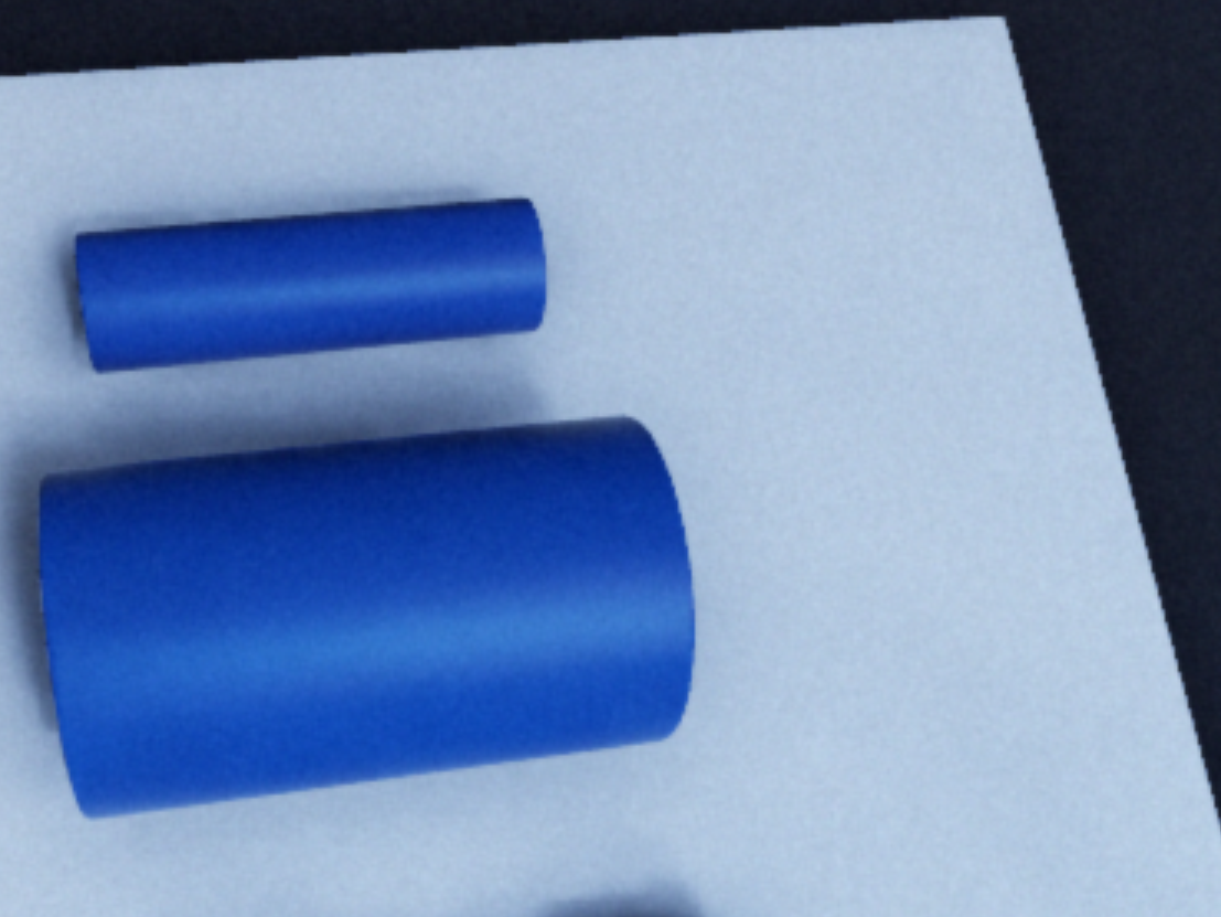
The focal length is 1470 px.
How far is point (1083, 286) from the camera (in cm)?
19.2
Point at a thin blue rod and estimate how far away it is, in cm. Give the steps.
Location: (289, 292)
Edges: (80, 304), (545, 262)
Size in pixels = sqrt((545 - 80)^2 + (304 - 262)^2) = 467 px
Real size: about 4.9 cm
Depth = focal length * real size / size in pixels = 1470 * 4.9 / 467 = 15.4 cm
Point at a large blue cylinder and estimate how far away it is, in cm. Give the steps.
Location: (243, 594)
Edges: (46, 648), (690, 568)
Size in pixels = sqrt((690 - 46)^2 + (648 - 568)^2) = 649 px
Real size: about 5.7 cm
Depth = focal length * real size / size in pixels = 1470 * 5.7 / 649 = 12.9 cm
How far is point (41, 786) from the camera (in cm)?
15.3
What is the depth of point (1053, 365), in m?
0.181
